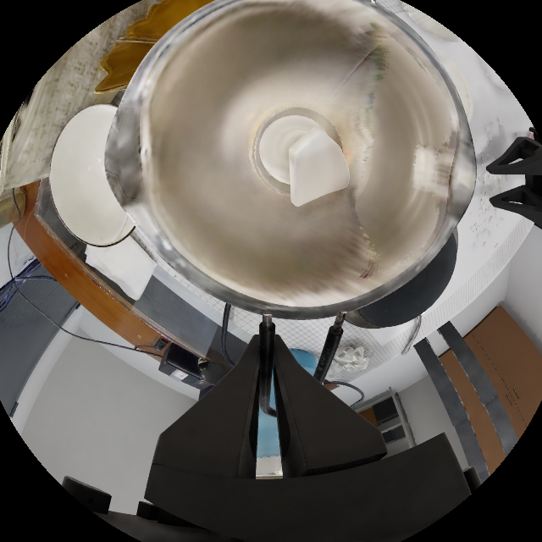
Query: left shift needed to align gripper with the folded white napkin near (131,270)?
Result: Yes.
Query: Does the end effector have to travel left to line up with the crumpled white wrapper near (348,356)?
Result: No.
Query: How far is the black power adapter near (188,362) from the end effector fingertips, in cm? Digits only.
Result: 21.9
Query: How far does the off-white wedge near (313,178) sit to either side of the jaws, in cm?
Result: right 2.2
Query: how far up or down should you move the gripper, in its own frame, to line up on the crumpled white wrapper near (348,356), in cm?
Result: down 14.2
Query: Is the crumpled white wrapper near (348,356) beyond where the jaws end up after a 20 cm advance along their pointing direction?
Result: No.
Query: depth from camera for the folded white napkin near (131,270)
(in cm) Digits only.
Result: 19.9
